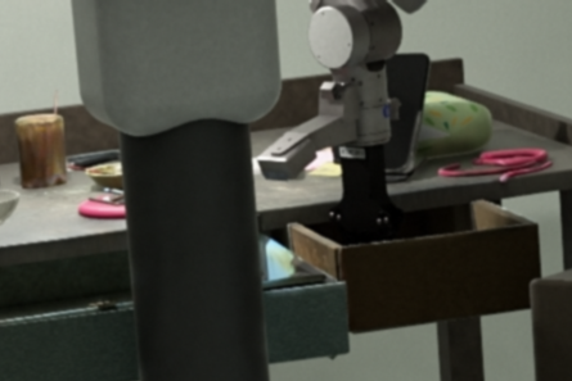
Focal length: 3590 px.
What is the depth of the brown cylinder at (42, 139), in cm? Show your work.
Actual size ~ 5.6 cm
Opposite edges: (16, 142), (64, 137)
Size in pixels = sqrt((64 - 16)**2 + (142 - 137)**2) = 48 px
Depth = focal length * actual size / size in pixels = 3590 * 5.6 / 48 = 418.8 cm
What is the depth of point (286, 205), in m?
3.94
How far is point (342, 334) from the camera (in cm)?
373.9
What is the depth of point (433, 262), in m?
3.82
